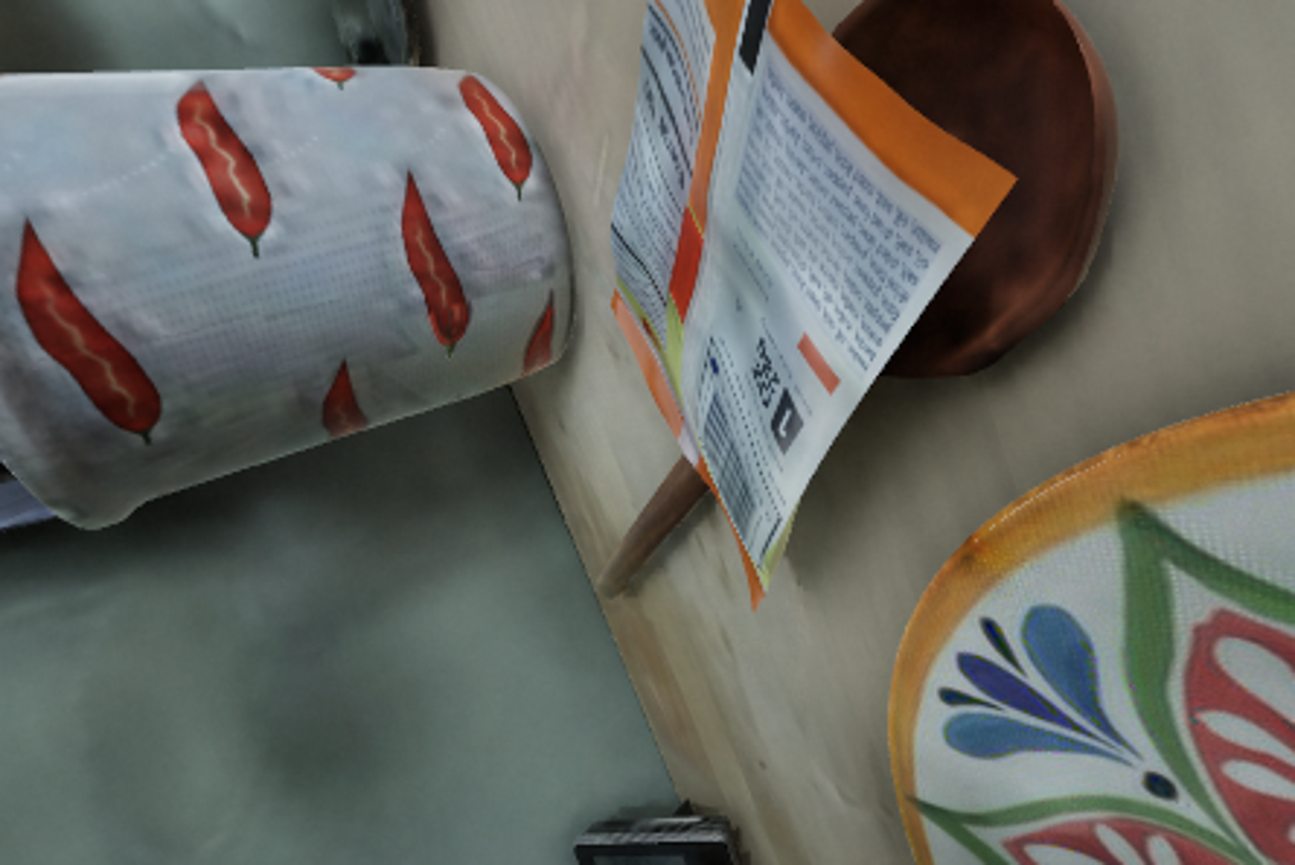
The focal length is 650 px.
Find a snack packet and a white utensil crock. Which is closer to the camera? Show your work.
Snack packet: pixel (801, 219), depth ≈ 10.7 cm
White utensil crock: pixel (391, 260), depth ≈ 21.5 cm
Comparison: 10.7 < 21.5
Closer to the camera: snack packet
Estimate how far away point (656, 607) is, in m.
0.328
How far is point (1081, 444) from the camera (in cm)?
13.0
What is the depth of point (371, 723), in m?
0.327
